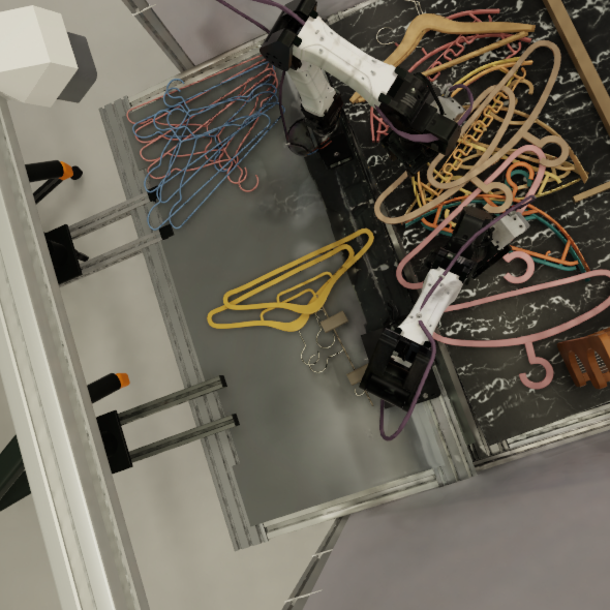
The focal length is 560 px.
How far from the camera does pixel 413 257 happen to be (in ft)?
4.402

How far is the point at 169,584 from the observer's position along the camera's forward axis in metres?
2.151

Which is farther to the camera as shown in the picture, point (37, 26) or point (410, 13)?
point (410, 13)

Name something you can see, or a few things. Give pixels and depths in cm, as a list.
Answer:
- wooden hanger (414, 27): 136.0 cm
- wooden clothes rack (595, 87): 127.5 cm
- beige plastic hanger (541, 143): 124.5 cm
- mustard hanger (313, 309): 136.1 cm
- pink plastic hanger (480, 343): 127.7 cm

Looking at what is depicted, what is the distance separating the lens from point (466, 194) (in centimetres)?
129.5

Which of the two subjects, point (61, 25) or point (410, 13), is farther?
point (410, 13)

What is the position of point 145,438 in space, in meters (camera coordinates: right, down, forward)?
(-0.641, 0.538, 2.239)

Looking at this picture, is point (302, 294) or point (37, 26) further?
point (302, 294)

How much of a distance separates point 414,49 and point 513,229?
562 millimetres

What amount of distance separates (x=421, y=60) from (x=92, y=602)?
4.421 ft

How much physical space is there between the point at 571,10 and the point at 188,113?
95.9 cm

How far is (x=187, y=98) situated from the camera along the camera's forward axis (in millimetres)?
1500

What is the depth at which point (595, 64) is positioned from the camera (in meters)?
1.306

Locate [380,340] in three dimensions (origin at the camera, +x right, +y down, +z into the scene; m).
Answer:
(0.120, 0.057, 0.889)

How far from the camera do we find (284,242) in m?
1.413

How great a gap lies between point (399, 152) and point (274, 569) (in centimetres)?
162.1

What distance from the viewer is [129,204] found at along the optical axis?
1519mm

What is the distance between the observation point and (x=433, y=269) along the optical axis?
995mm
